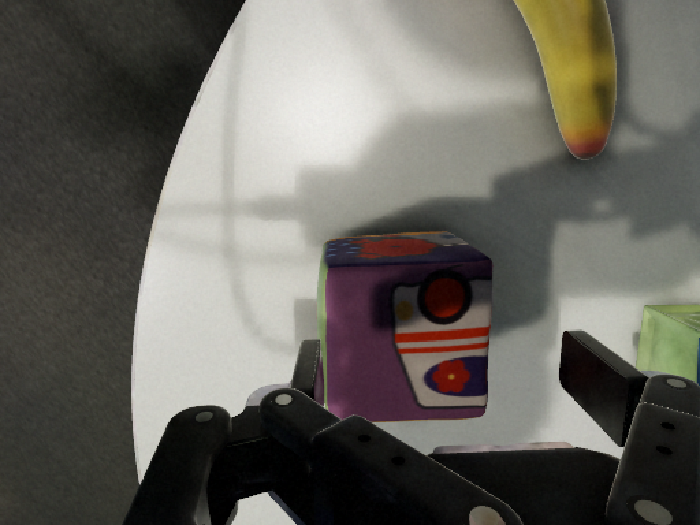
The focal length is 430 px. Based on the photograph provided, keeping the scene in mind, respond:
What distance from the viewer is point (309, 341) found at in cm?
14.9

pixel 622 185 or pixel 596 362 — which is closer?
pixel 596 362

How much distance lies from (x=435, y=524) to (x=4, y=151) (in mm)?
1228

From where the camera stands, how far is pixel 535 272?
0.883 ft

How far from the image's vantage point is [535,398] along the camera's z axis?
0.949 feet

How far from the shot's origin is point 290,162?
0.254 m

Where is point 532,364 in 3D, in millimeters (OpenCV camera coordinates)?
(119, 66, 283)

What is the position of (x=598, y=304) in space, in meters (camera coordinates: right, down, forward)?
(0.157, 0.026, 0.274)

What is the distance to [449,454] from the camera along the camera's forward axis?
91 millimetres

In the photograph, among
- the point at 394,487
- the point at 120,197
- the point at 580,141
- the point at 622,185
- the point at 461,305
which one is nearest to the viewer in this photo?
the point at 394,487

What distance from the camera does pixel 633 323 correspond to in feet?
0.909

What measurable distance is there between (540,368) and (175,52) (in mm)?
958

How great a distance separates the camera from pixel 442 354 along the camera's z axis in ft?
0.632

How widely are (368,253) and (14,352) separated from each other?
1.233 metres

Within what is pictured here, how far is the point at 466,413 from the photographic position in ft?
0.662

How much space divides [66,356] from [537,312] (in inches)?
46.11

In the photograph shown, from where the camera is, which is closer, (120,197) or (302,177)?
(302,177)
